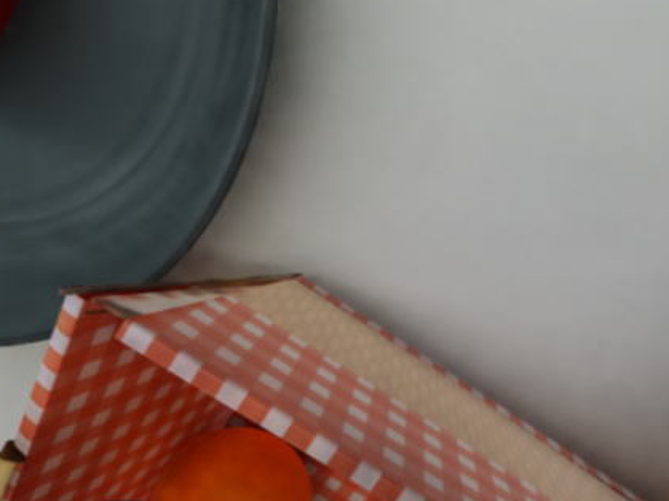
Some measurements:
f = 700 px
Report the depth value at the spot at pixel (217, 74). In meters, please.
Somewhere near 0.221 meters.
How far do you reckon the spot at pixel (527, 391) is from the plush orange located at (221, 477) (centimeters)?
Roughly 10.7 centimeters.
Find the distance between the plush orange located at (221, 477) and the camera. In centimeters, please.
The plush orange located at (221, 477) sits about 23.2 centimeters away.
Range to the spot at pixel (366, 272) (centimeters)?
Close to 23.7 centimeters.
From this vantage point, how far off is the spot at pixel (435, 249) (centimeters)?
The camera is 22.7 centimeters from the spot at pixel (435, 249).
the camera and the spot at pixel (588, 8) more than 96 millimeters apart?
Yes.
